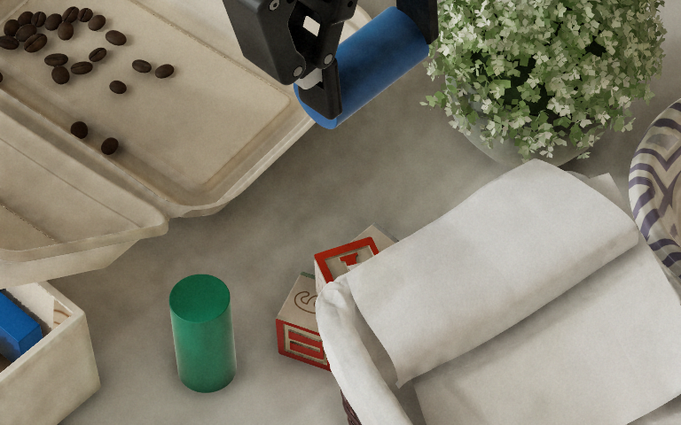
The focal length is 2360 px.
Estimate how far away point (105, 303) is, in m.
1.173
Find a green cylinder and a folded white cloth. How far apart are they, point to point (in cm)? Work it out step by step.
Green cylinder: at (212, 345), depth ~ 110.8 cm
Folded white cloth: at (455, 303), depth ~ 104.6 cm
Offset in the image plane ~ 11.3 cm
Depth offset = 110.8 - 104.6 = 6.2 cm
Total distance = sqrt(offset in the image plane**2 + depth offset**2) = sqrt(11.3**2 + 6.2**2) = 12.9 cm
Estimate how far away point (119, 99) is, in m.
1.246
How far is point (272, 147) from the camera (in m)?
1.228
